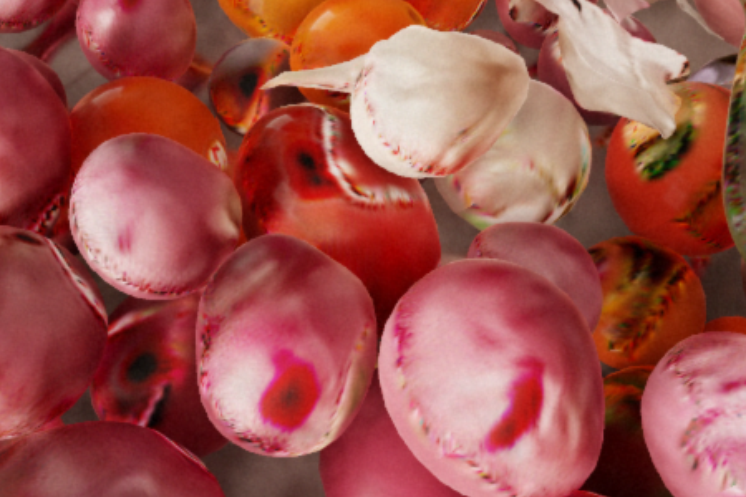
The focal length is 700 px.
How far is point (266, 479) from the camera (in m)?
0.181
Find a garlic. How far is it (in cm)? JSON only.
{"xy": [433, 101], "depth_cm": 14.6}
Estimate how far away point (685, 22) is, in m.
0.235
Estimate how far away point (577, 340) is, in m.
0.115
